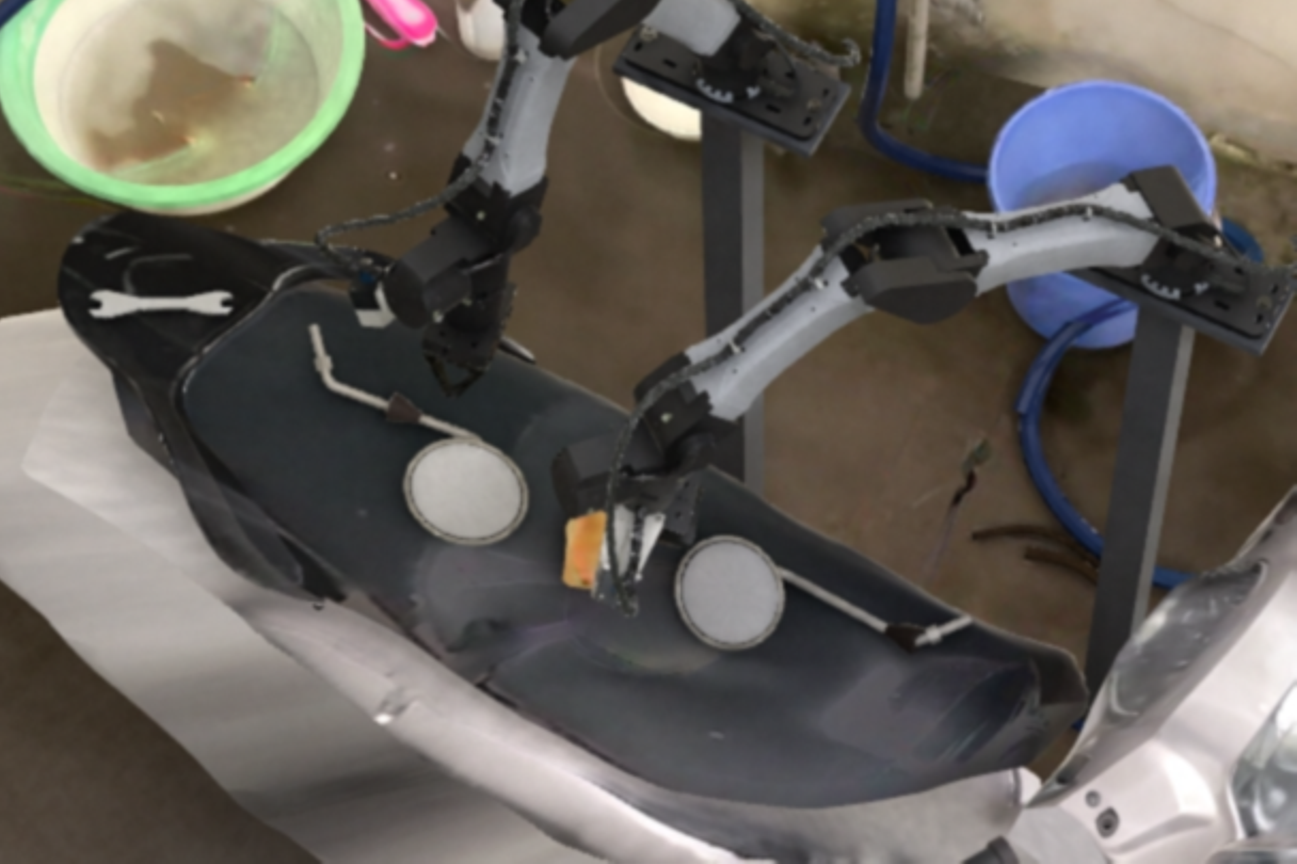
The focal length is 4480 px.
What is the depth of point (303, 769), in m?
4.333
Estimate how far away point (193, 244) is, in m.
4.348
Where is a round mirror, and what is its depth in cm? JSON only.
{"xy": [728, 577], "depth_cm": 419.1}
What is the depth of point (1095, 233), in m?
3.928
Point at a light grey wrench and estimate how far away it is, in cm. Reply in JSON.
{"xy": [205, 304], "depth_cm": 429.7}
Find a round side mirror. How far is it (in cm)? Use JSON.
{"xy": [481, 506], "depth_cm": 420.6}
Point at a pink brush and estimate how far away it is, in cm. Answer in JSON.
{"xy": [393, 1], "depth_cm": 545.3}
